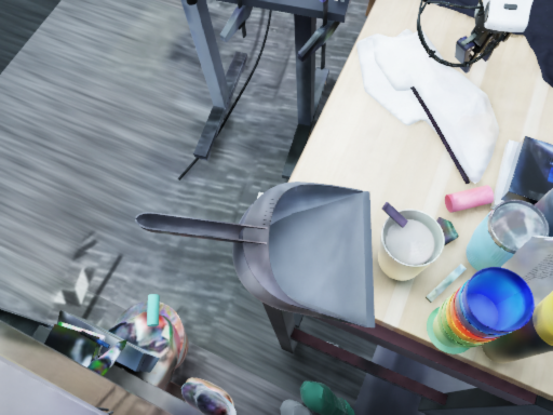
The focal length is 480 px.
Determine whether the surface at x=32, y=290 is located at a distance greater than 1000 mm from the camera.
Yes
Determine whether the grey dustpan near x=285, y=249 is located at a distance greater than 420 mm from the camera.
Yes
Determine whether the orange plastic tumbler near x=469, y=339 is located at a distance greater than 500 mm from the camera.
Yes
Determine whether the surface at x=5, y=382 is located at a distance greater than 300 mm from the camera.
Yes
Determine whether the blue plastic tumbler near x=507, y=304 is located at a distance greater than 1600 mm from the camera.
No
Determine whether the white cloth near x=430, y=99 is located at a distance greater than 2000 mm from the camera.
No
